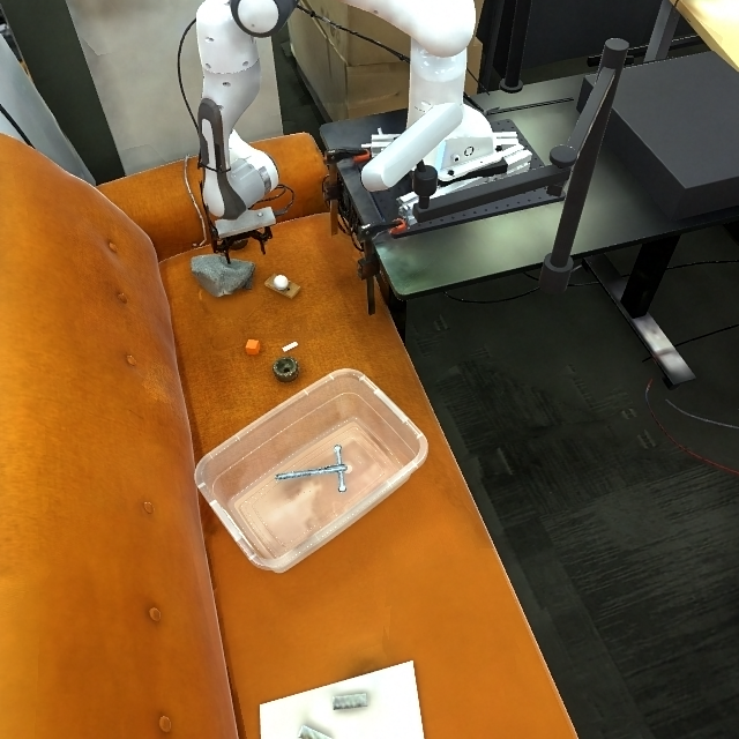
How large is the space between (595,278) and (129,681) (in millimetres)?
1964

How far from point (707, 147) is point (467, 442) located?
0.975 metres

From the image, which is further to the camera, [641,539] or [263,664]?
[641,539]

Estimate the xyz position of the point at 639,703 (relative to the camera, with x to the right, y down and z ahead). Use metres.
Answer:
(0.616, 0.764, 1.664)

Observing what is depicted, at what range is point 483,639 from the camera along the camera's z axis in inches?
52.33

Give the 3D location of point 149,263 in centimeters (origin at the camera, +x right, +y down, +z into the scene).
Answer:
(-53.9, -25.9, 178.5)

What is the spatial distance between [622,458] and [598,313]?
0.548 meters

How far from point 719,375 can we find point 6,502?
198.2 centimetres

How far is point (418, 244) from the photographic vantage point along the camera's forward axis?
1.527m

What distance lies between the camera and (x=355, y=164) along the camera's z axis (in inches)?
66.56

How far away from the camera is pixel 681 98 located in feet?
5.508

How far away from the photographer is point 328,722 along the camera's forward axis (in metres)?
1.252

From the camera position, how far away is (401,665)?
1.294 meters

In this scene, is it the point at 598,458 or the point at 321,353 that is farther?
the point at 598,458

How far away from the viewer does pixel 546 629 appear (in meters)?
1.768

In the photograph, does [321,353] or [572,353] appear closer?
[321,353]

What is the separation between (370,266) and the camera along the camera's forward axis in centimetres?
156.9
